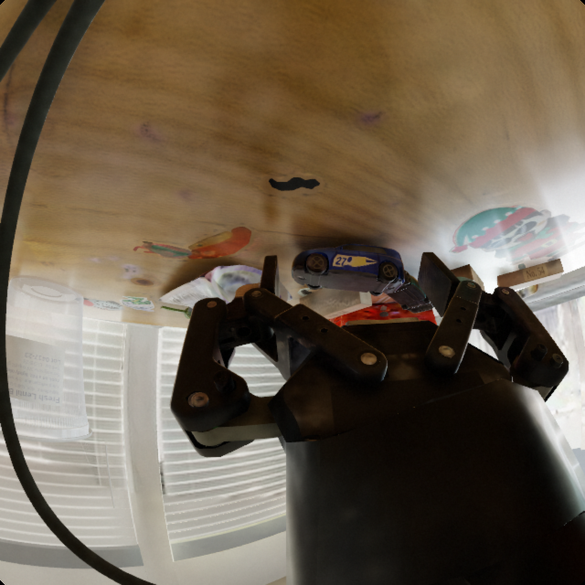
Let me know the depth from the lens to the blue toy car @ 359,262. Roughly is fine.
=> around 16 cm
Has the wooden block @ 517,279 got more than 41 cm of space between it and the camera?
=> no
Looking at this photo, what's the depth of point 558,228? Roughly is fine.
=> around 14 cm
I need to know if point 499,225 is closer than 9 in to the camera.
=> yes
